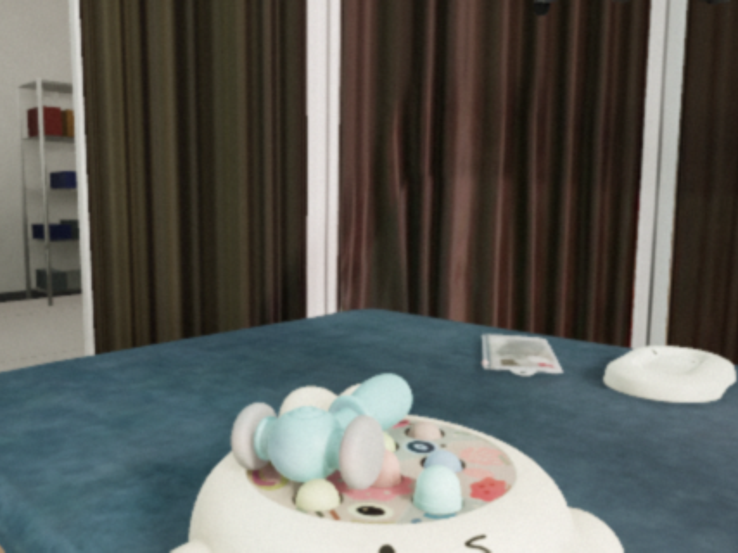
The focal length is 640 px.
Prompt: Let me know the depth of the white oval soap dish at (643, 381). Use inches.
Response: approximately 24.6 inches

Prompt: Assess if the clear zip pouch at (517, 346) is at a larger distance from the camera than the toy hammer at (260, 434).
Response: yep

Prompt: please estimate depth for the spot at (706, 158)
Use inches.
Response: approximately 36.1 inches

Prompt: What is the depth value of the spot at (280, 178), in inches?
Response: approximately 47.5 inches

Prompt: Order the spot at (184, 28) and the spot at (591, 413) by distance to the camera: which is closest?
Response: the spot at (591, 413)

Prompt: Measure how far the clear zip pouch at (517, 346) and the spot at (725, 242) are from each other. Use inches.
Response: approximately 13.6 inches

